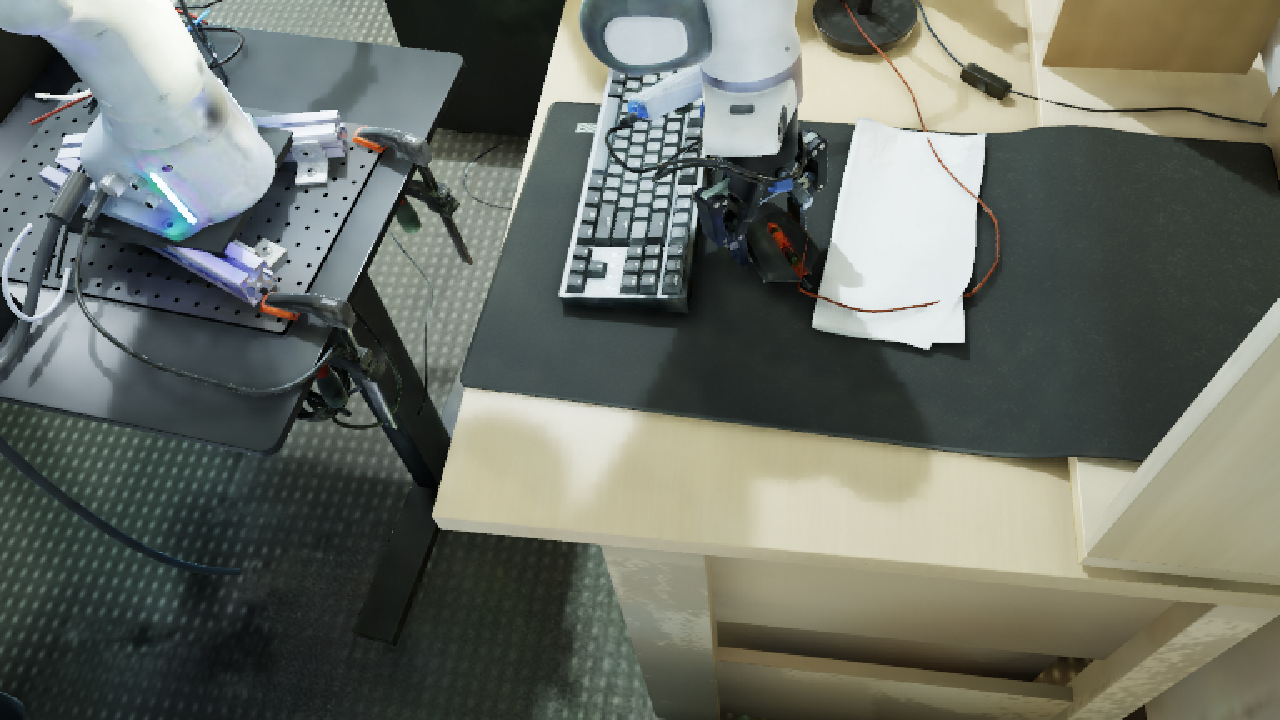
Would you mind estimating how wide the white paper sheet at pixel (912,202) is? -> 14.4 cm
